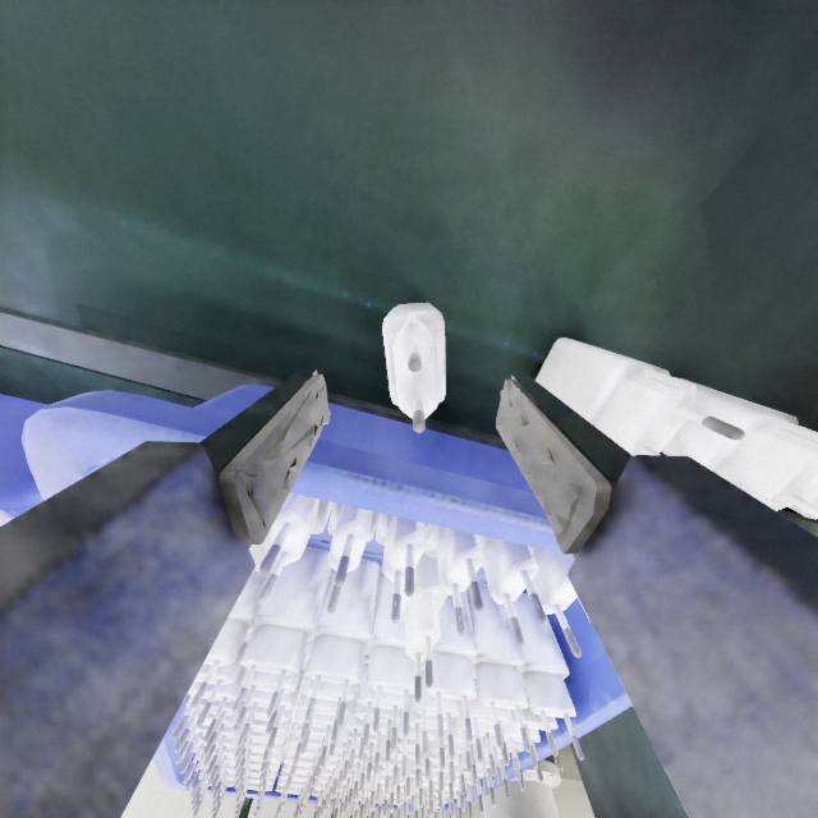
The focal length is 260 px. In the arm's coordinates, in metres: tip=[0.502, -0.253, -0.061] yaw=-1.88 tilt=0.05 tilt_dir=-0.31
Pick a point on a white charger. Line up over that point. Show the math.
White charger: at (412, 340)
Spot straight below the gripper: (413, 379)
Gap right in the image ~ -0.001 m
Gap up in the image ~ 0.013 m
Image right, in the arm's axes = (cos(yaw), sin(yaw)) = (cos(-1.88), sin(-1.88)) = (-0.304, -0.953)
Image up, in the arm's axes = (-sin(yaw), cos(yaw)) = (0.953, -0.304)
Move = gap right * image right + gap up * image up = -0.001 * (-0.304, -0.953) + 0.013 * (0.953, -0.304) = (0.013, -0.003) m
Goal = tip + move = (0.502, -0.253) + (0.013, -0.003) = (0.515, -0.256) m
Length of the move = sqrt(0.013**2 + (-0.003)**2) = 0.013 m
Lined up before moving (within 0.02 m)? 0.013 < 0.02, so yes
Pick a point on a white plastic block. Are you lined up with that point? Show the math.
White plastic block: at (331, 656)
Spot straight below the gripper: (413, 379)
Gap right in the image ~ -0.047 m
Gap up in the image ~ -0.189 m
Image right, in the arm's axes = (cos(yaw), sin(yaw)) = (cos(-1.88), sin(-1.88)) = (-0.304, -0.953)
Image up, in the arm's axes = (-sin(yaw), cos(yaw)) = (0.953, -0.304)
Move = gap right * image right + gap up * image up = -0.047 * (-0.304, -0.953) + (-0.189) * (0.953, -0.304) = (-0.166, 0.102) m
Goal = tip + move = (0.502, -0.253) + (-0.166, 0.102) = (0.336, -0.151) m
Length of the move = sqrt((-0.166)**2 + 0.102**2) = 0.195 m
Lined up (within 0.02 m)? 0.195 >= 0.02, so no
